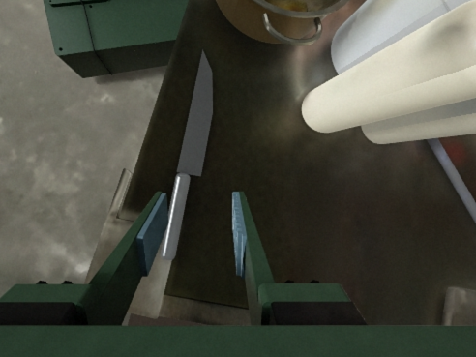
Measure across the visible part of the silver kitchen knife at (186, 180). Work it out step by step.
Real size: about 27.2 cm
Edges: (170, 260), (210, 67)
Size in pixels = sqrt((210 - 170)^2 + (260 - 67)^2) = 197 px
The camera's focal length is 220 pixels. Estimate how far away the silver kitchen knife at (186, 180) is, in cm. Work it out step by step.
Depth = focal length * real size / size in pixels = 220 * 27.2 / 197 = 30.4 cm
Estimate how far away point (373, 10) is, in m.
0.279
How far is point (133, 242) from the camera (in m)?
0.097
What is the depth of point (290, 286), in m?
0.066
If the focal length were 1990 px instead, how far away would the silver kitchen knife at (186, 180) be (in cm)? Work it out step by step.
Depth = focal length * real size / size in pixels = 1990 * 27.2 / 197 = 274.8 cm
